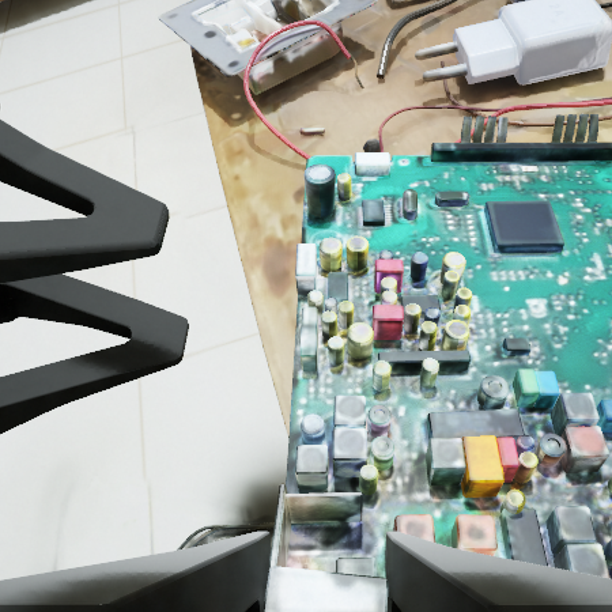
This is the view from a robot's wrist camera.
the white phone charger @ 521,29 z distance from camera (cm)	26.2
the surface at 331,355 camera range (cm)	16.0
camera range to the surface at 199,554 (cm)	7.9
the surface at 499,460 z-depth (cm)	13.4
shallower of the surface at 588,165 and the surface at 550,312	surface at 550,312
